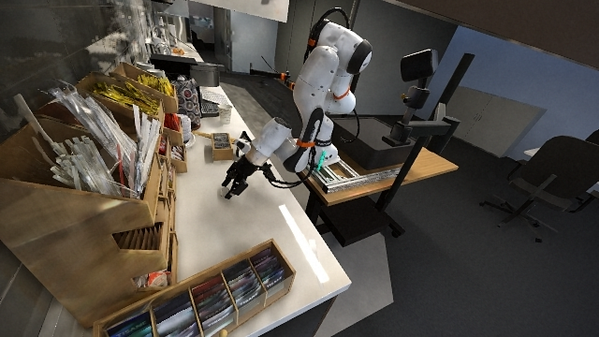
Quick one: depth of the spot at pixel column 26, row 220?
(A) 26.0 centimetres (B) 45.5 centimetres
A
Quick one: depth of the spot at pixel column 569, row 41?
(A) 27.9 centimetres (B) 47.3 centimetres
A
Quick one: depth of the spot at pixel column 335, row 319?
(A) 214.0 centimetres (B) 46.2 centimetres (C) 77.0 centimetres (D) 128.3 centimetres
D
